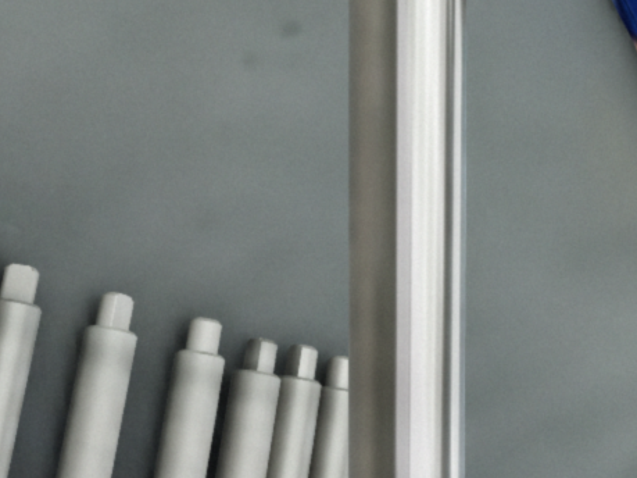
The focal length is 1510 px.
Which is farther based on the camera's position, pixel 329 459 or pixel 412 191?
pixel 329 459

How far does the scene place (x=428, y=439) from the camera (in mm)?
100

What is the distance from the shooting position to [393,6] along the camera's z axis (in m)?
0.096

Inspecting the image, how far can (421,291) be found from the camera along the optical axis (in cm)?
9.8

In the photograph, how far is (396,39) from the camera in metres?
0.097

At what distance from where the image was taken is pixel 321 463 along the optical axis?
24.9 centimetres

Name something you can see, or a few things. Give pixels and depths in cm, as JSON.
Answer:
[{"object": "steel rod", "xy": [389, 302], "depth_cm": 9.9}]

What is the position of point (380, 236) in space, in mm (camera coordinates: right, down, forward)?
(4, 0, 98)

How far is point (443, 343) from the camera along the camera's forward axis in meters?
0.100

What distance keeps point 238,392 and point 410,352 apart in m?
0.146

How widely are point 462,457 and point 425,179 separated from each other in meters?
0.019

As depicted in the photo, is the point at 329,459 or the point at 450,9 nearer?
the point at 450,9

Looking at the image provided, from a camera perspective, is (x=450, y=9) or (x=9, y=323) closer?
(x=450, y=9)

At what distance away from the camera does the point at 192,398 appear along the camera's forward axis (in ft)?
0.775

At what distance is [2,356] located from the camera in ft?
0.721

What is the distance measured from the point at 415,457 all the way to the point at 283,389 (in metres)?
0.148

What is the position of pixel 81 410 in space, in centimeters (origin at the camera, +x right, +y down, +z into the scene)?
(-3.5, 2.5, 22.7)
